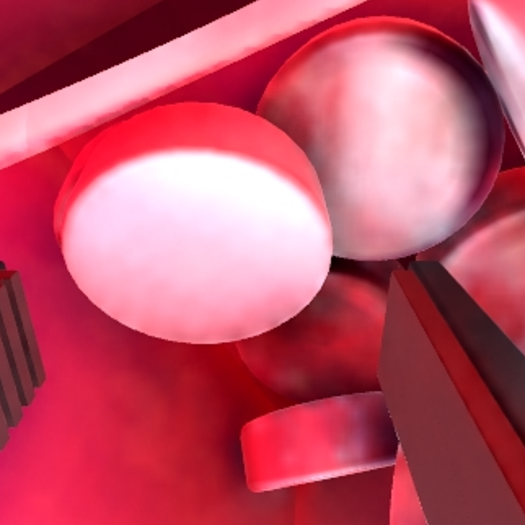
Question: Sideways distance, fingertips to the disc at (310, 444)?
Answer: right: 0.8 inches

Question: State the lateral offset of the spot at (154, 333) with respect to the gripper tips.
Answer: left: 0.5 inches

Question: Need the left-right offset of the spot at (493, 294) wrt the fingertips.
Answer: right: 2.4 inches

